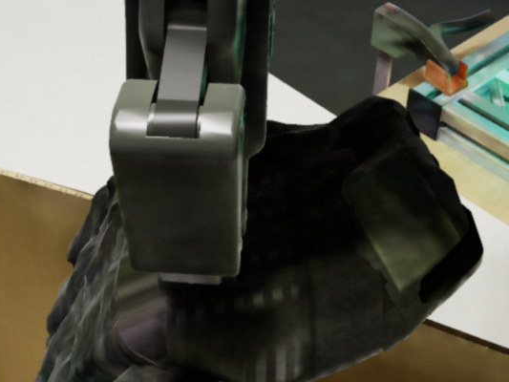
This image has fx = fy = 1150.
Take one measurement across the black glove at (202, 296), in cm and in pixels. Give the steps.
Real size ≈ 14.3 cm
Opposite edges: (45, 353), (461, 203)
Apparent size = √((461 - 45)² + (353 - 203)²) = 442 px
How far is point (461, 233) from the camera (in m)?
0.328
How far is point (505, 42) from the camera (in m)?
1.135
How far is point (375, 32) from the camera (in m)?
1.112
